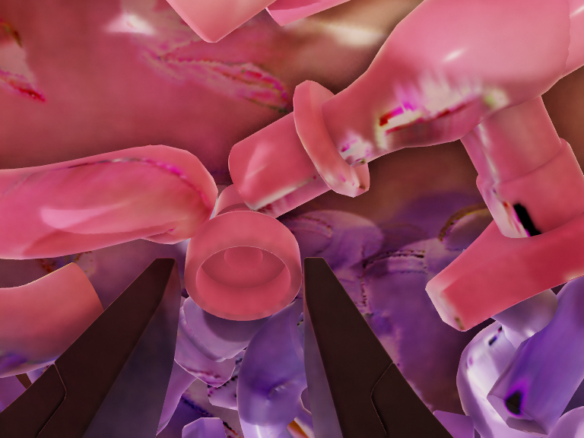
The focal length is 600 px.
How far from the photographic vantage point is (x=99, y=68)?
0.13 meters

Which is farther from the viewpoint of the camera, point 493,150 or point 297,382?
point 297,382

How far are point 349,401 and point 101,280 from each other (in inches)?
3.74

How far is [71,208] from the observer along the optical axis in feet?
0.35

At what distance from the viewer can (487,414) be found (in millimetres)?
152

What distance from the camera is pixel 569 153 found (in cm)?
11.2

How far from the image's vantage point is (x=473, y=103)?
106mm

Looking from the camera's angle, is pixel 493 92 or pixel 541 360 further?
pixel 541 360

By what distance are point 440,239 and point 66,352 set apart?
0.10m

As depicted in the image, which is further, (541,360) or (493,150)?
(541,360)

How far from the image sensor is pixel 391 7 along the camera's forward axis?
0.409 feet

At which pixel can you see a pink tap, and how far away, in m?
(499, 74), 0.102 m

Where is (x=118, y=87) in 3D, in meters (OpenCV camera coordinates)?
(-0.038, -0.029, 0.131)

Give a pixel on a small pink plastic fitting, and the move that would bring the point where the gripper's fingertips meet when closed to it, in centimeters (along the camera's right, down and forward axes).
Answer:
(251, 265), offset (0.1, -0.2, 0.9)

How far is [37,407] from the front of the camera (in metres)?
0.08

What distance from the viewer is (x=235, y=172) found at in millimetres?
124

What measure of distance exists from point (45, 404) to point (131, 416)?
1.7 centimetres

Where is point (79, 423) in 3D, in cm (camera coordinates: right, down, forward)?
(-2.8, 2.7, 8.0)

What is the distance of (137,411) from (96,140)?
66mm
